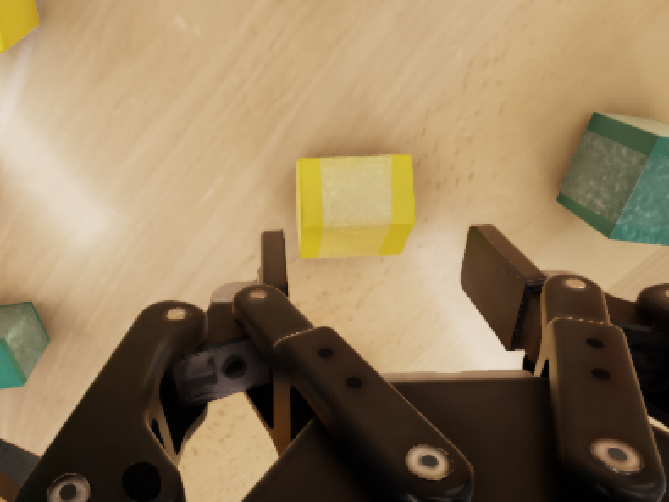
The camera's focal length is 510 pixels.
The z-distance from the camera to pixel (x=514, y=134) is 218 millimeters.
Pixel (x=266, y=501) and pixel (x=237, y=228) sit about 162 millimeters from each other.
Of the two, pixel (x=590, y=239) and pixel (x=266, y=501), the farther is pixel (x=590, y=239).
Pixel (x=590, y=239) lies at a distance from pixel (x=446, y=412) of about 187 millimeters.
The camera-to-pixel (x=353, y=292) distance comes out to 241 millimeters.
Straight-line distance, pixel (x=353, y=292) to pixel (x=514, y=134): 93 millimeters.
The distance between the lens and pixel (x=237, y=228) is 219 millimeters.
